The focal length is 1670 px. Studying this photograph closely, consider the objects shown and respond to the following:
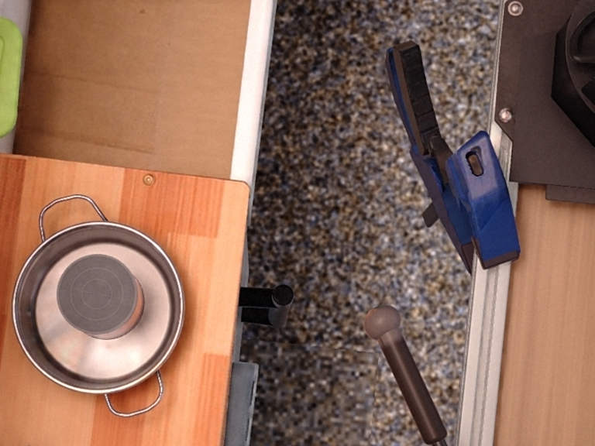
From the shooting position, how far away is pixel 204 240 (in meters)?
0.988

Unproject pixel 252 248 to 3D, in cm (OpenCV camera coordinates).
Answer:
(-4.1, 2.3, 152.1)

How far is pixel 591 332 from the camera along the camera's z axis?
986 mm

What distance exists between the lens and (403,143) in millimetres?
1536

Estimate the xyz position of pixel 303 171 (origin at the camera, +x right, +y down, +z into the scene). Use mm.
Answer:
(5, -47, 1531)

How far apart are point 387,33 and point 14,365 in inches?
26.63

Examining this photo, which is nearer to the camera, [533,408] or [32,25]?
[533,408]

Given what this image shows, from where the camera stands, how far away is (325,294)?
1.517m

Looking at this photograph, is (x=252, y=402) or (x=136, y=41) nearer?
(x=136, y=41)

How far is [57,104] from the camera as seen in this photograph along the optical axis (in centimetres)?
109.9

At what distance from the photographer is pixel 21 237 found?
0.985 m

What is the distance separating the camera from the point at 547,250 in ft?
3.253

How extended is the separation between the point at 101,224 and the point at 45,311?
0.067 metres

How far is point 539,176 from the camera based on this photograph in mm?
971

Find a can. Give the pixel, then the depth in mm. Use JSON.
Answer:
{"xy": [84, 298], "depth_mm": 918}

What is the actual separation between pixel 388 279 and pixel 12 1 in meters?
0.585

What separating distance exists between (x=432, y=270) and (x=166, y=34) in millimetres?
499

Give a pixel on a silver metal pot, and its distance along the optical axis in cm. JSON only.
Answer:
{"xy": [122, 368], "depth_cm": 97.5}

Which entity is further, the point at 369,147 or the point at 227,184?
the point at 369,147
